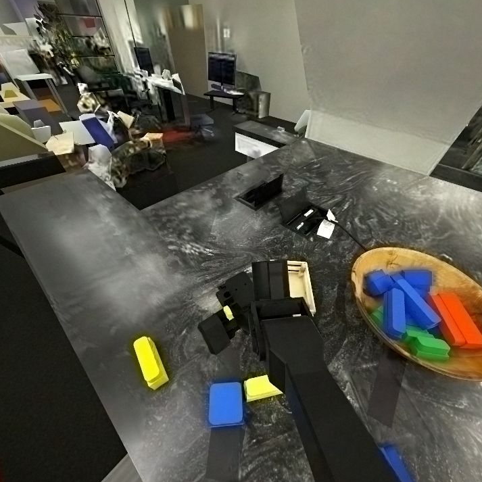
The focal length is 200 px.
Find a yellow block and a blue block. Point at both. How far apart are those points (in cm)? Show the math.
Yellow block: at (152, 367), depth ~ 40.9 cm
Blue block: at (231, 395), depth ~ 38.3 cm
Difference in the image plane ~ 16.5 cm
Depth difference = 40.9 - 38.3 = 2.6 cm
Distance = sqrt(difference in the image plane**2 + depth difference**2) = sqrt(16.5**2 + 2.6**2) = 16.7 cm
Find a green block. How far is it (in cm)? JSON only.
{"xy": [440, 354], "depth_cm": 46.5}
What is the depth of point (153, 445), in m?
0.374
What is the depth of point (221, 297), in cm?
34.5
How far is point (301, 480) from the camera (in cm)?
35.3
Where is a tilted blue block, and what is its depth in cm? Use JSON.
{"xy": [412, 303], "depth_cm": 52.0}
